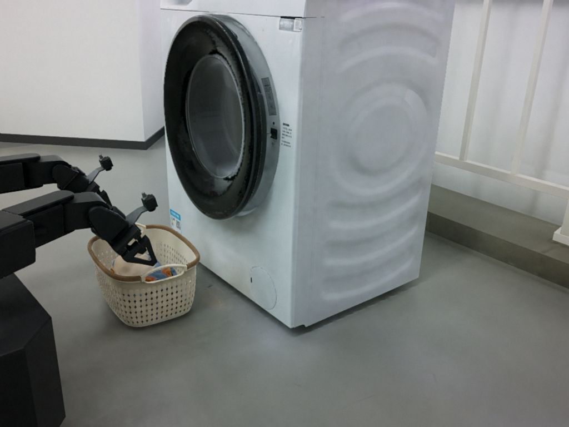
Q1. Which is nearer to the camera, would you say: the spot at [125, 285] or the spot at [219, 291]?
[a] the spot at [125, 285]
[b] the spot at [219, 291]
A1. [a] the spot at [125, 285]

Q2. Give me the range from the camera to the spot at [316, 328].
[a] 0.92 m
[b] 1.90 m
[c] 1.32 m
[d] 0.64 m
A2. [c] 1.32 m

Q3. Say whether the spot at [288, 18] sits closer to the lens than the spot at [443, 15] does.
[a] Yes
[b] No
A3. [a] Yes

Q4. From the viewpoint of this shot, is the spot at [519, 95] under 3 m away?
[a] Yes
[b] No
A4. [a] Yes

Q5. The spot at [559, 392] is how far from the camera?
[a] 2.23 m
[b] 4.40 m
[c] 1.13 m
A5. [c] 1.13 m

